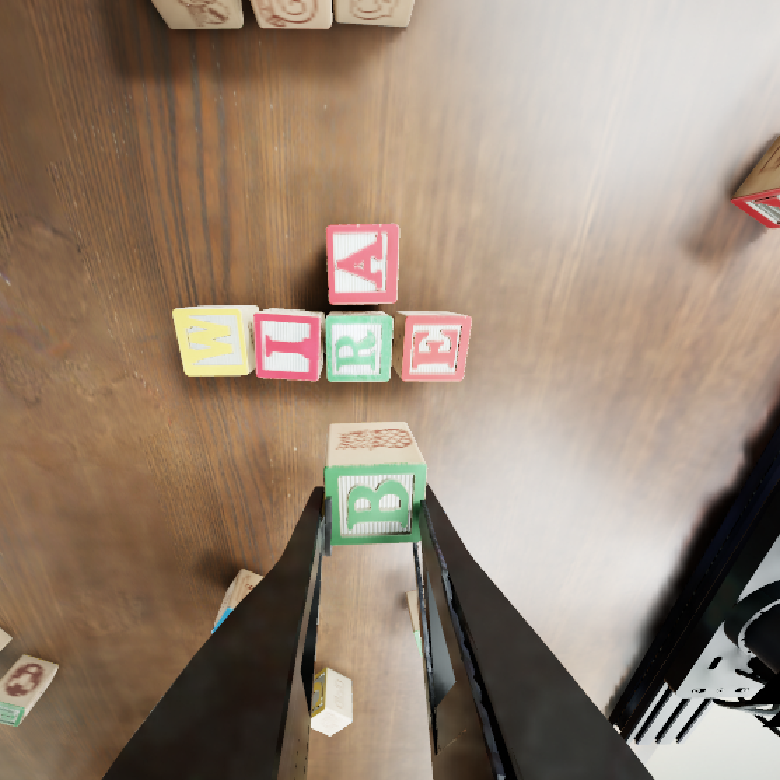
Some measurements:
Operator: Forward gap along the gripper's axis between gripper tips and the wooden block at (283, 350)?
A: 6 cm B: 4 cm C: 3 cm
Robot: A
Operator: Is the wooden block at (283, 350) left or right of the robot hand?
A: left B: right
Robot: A
